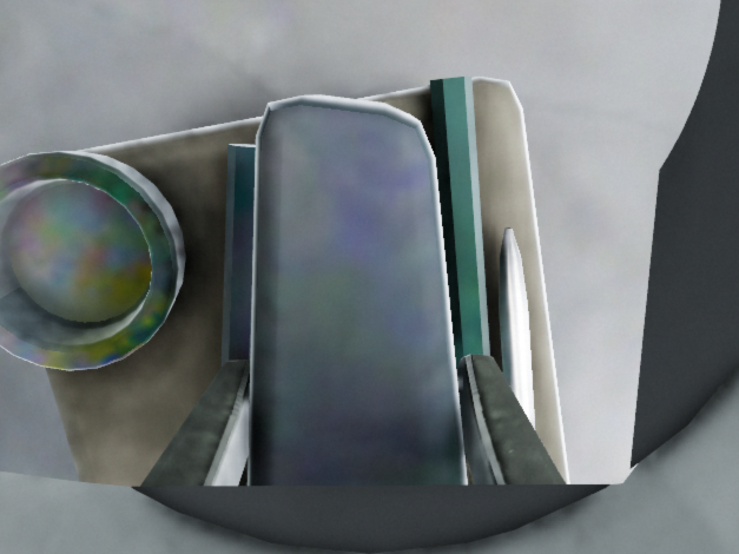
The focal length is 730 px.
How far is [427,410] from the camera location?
0.102 metres

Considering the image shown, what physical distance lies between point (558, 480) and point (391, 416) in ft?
0.082

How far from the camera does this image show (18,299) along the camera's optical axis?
0.145 metres

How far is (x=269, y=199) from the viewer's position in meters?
0.096

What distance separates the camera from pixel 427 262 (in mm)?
98

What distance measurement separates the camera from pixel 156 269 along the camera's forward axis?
13.6 cm

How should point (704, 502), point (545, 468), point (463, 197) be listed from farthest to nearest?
point (463, 197), point (545, 468), point (704, 502)

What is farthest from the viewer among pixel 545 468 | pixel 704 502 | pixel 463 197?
pixel 463 197

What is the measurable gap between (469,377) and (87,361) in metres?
0.075

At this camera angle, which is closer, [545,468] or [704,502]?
[704,502]

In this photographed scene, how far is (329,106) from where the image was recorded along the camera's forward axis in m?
0.094

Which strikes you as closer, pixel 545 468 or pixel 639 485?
pixel 639 485

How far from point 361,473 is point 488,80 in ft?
0.274

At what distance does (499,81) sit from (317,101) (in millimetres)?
64

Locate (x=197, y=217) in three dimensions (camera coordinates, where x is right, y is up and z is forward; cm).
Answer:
(-3.5, 1.2, 14.7)

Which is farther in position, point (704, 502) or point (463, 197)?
point (463, 197)

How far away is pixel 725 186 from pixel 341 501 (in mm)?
12

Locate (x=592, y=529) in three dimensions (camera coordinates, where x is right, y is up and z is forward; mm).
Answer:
(6, -6, 19)

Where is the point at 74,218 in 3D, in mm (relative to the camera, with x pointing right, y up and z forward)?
(-58, 11, 144)

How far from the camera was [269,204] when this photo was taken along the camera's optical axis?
9.6 centimetres

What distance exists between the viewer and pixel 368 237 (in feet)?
0.316

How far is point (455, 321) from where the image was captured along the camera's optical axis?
0.487 ft
